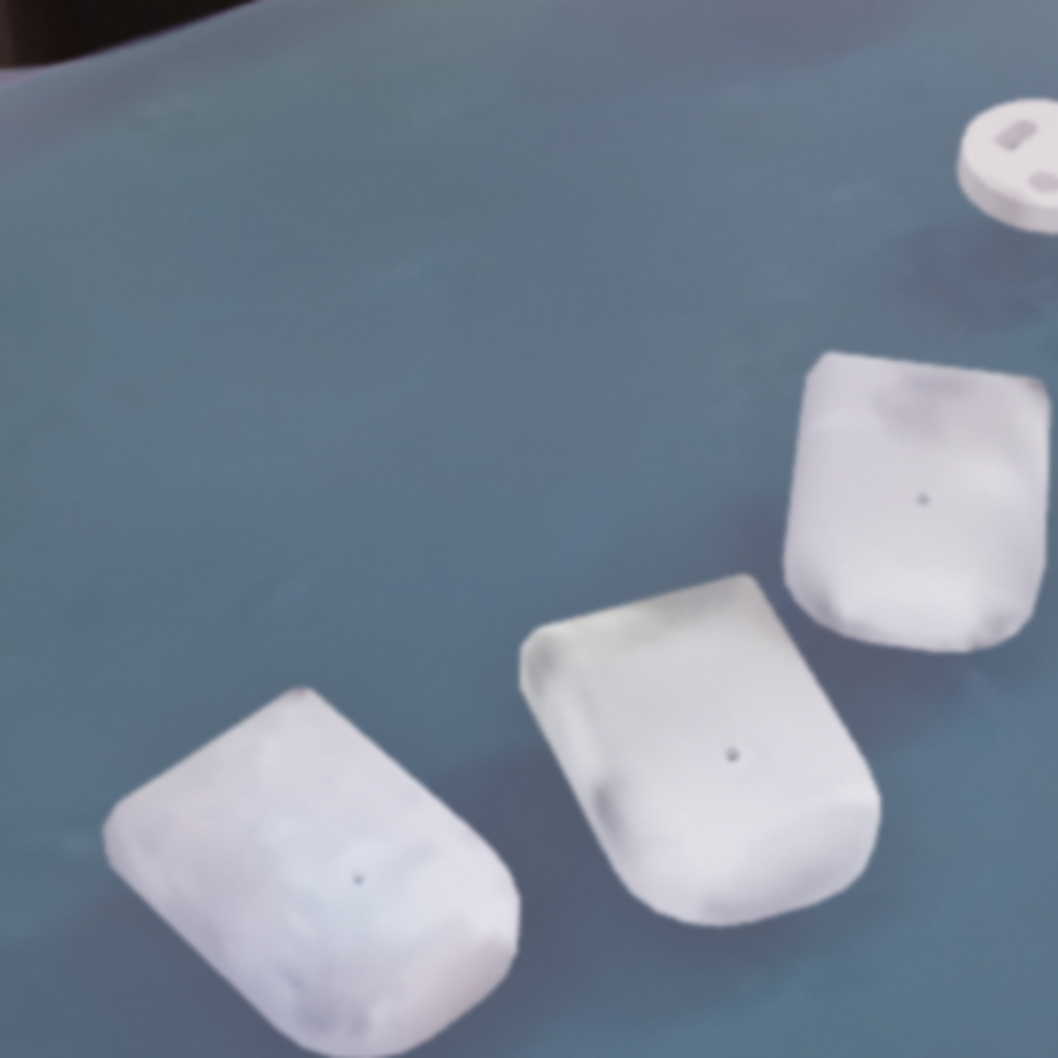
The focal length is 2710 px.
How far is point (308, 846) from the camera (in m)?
0.214
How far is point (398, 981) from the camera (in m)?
0.206
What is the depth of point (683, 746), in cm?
22.0
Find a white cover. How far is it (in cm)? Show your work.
Pixel: (909, 458)
Endpoints: (790, 490), (1045, 522)
Span in the image = sqrt((1045 - 790)^2 + (522 - 490)^2) = 257 px
Physical span ≈ 2.2 cm
Distance = focal length * physical span / span in the image = 2710 * 2.2 / 257 = 23.2 cm
